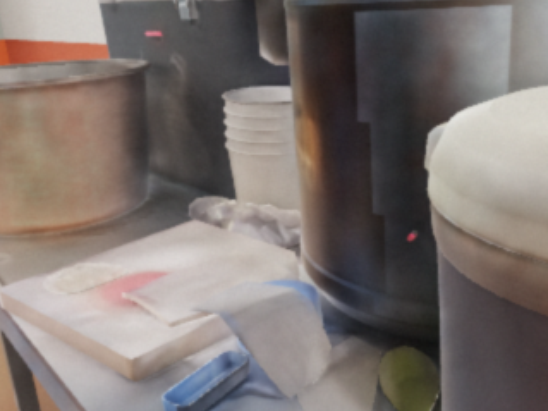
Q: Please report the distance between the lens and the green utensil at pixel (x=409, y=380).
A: 51.0 cm
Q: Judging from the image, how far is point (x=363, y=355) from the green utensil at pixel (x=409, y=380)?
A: 5.8 cm
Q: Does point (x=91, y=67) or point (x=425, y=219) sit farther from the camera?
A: point (x=91, y=67)
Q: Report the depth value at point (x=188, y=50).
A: 101.8 cm
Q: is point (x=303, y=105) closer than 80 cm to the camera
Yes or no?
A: yes
